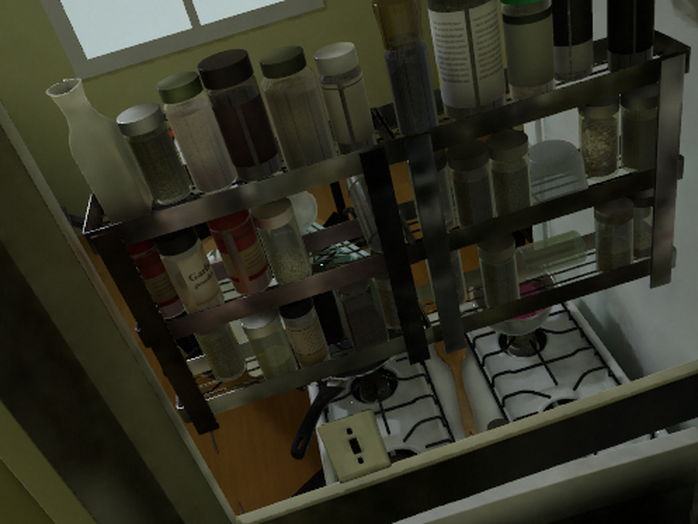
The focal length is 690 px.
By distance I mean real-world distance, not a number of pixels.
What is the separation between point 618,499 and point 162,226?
871 mm

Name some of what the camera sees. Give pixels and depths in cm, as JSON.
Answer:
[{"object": "spice jar", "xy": [188, 125], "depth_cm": 65.6}]

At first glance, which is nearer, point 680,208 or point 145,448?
point 145,448

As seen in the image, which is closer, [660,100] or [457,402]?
[660,100]

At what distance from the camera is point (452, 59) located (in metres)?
0.66

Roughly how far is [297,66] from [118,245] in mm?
239

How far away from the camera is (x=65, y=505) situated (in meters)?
0.62

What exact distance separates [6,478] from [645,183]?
0.70 m

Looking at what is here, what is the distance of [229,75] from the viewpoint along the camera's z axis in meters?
0.63

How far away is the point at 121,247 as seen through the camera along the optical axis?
66.5cm

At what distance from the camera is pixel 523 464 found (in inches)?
38.42

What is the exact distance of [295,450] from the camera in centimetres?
127.9

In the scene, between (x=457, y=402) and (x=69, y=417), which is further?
(x=457, y=402)

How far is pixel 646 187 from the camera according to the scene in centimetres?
76.4

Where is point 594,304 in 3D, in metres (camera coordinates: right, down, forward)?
(0.541, 0.093, 1.519)

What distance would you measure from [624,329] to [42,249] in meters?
1.14

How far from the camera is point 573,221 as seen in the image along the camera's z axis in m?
1.49

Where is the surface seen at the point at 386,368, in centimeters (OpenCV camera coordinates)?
(8.3, 23.3, 150.7)
